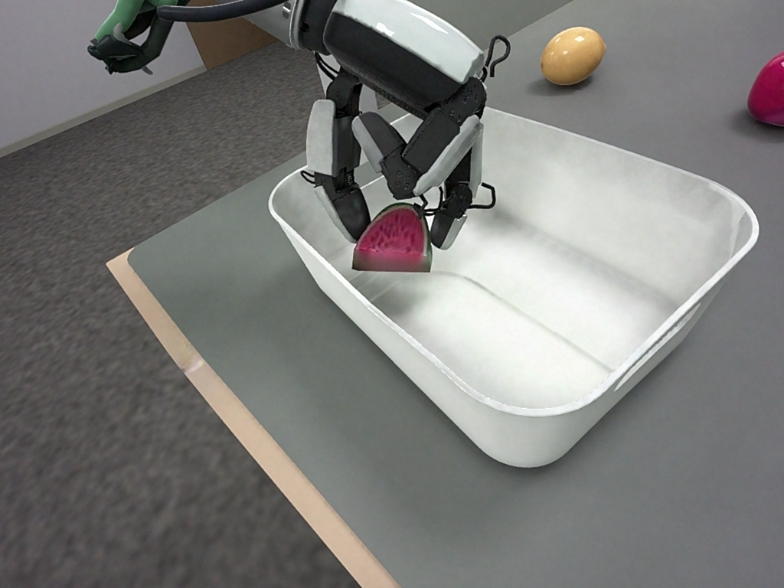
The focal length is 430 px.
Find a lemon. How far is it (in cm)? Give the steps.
Pixel: (559, 55)
Opposite edges: (554, 37), (590, 74)
Size in the image = √((590 - 554)² + (74 - 37)²) = 52 px
True size ≈ 6.8 cm
Distance from the camera = focal length · true size / size in the image = 430 · 6.8 / 52 = 56.2 cm
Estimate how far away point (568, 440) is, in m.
0.225
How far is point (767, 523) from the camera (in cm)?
21.9
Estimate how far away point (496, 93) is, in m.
0.611
